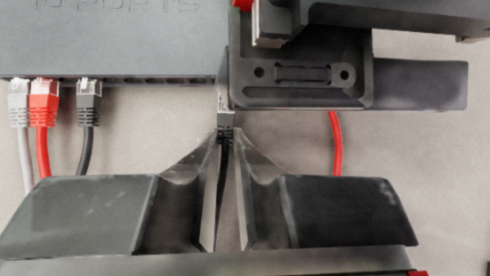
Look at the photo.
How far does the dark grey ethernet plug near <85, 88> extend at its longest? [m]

0.033 m

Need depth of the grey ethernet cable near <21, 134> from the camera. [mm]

140 mm

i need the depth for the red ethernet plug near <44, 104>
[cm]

14.0 cm

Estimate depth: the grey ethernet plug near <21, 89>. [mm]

141 mm

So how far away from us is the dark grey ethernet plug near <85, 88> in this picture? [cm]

14.2 cm

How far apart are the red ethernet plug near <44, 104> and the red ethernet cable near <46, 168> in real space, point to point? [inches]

1.7 in

